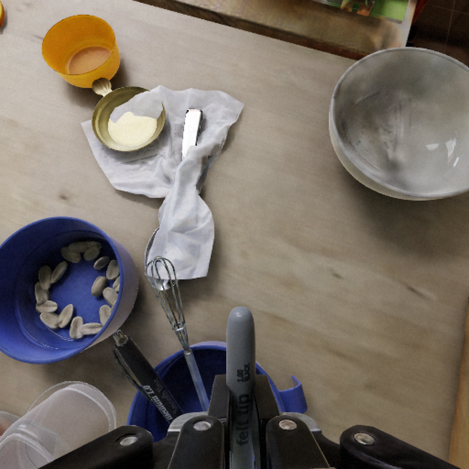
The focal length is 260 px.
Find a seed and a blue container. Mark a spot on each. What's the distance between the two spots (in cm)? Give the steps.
Seed: at (102, 282), depth ≈ 23.5 cm
Blue container: at (18, 326), depth ≈ 21.3 cm
Gap across the image ≈ 6.5 cm
Depth gap = 23.5 - 21.3 = 2.2 cm
Straight-line distance = sqrt(gap across the image^2 + depth gap^2) = sqrt(6.5^2 + 2.2^2) = 6.9 cm
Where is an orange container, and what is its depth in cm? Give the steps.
Position in the image: (76, 39)
Opposite edges: (48, 65), (115, 36)
Span in pixels = sqrt((115 - 48)^2 + (65 - 36)^2) = 73 px
Actual span ≈ 7.6 cm
Depth = focal length * actual span / span in pixels = 260 * 7.6 / 73 = 27.1 cm
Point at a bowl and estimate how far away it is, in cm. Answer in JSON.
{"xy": [418, 143], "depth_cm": 26.3}
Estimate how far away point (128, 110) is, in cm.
28.1
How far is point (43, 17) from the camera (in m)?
0.315
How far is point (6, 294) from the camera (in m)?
0.215
